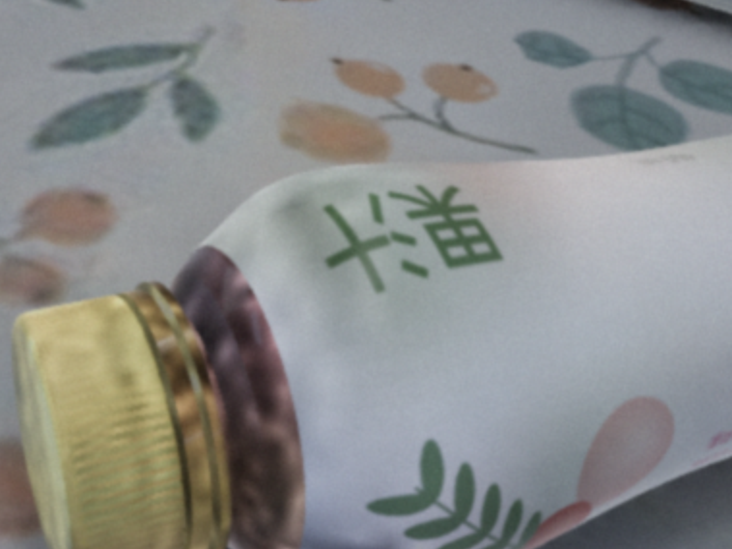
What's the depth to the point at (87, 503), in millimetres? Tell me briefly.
Depth: 136 millimeters.

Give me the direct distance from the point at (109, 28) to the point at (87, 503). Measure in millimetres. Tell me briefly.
Somewhere around 206 millimeters.

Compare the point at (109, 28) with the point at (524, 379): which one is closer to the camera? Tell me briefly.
It looks like the point at (524, 379) is nearer.

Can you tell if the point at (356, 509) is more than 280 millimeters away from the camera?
No.

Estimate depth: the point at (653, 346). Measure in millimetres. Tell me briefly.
Maybe 165 millimeters.

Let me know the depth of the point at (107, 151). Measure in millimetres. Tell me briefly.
It's about 262 millimeters away.

